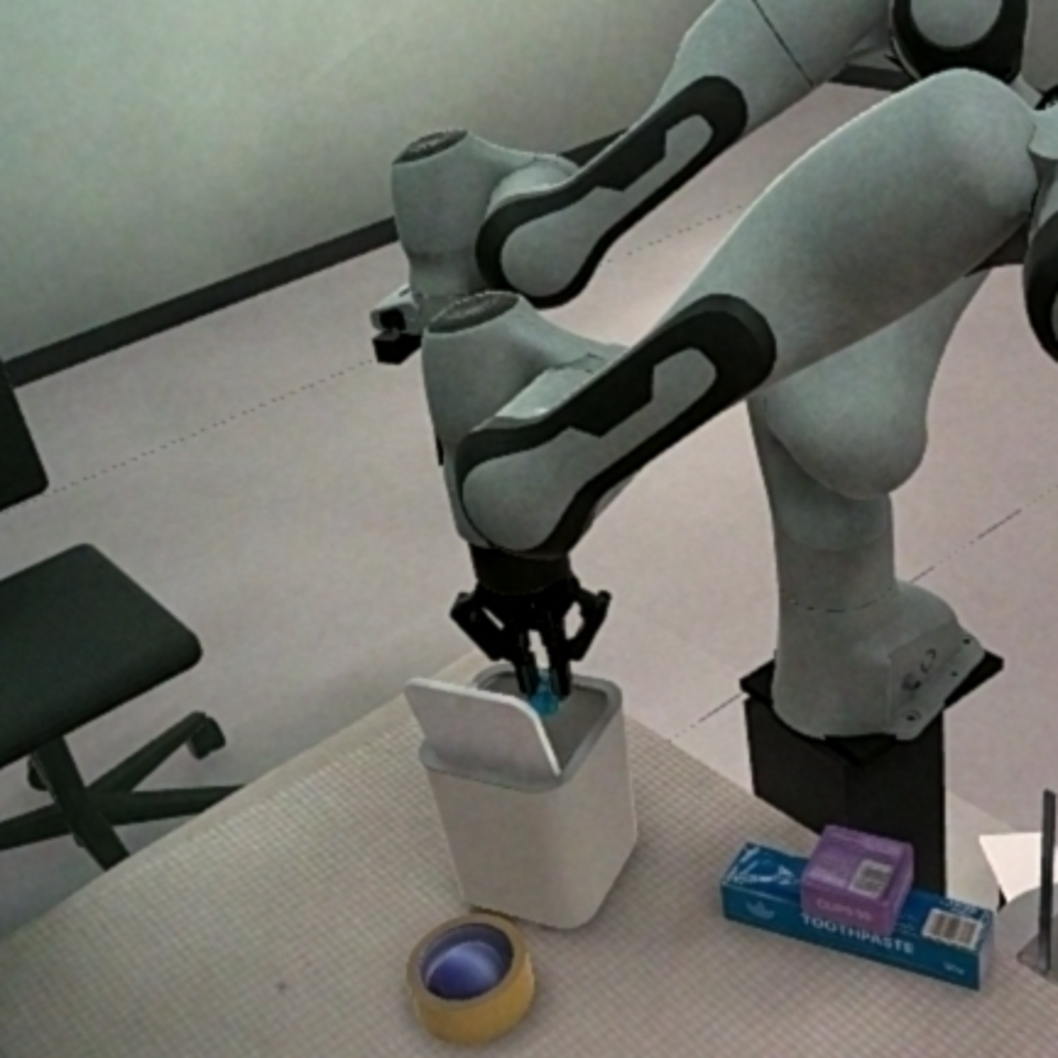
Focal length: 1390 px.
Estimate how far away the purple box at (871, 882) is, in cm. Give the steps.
Physical span ≈ 8.2 cm
Edge pixels: (805, 864), (908, 893)
Span in the image = √((908 - 805)² + (893 - 864)²) = 107 px
Depth = focal length · physical span / span in the image = 1390 · 8.2 / 107 = 106.5 cm
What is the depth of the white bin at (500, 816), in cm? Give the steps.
Physical span ≈ 16.8 cm
Edge pixels: (436, 807), (631, 784)
Span in the image = √((631 - 436)² + (807 - 784)²) = 196 px
Depth = focal length · physical span / span in the image = 1390 · 16.8 / 196 = 119.1 cm
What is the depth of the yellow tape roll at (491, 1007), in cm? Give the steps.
Physical span ≈ 10.1 cm
Edge pixels: (455, 918), (485, 1040)
Span in the image = √((485 - 455)² + (1040 - 918)²) = 126 px
Depth = focal length · physical span / span in the image = 1390 · 10.1 / 126 = 111.4 cm
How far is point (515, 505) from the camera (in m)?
0.867
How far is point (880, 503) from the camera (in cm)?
124.6
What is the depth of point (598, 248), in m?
1.152
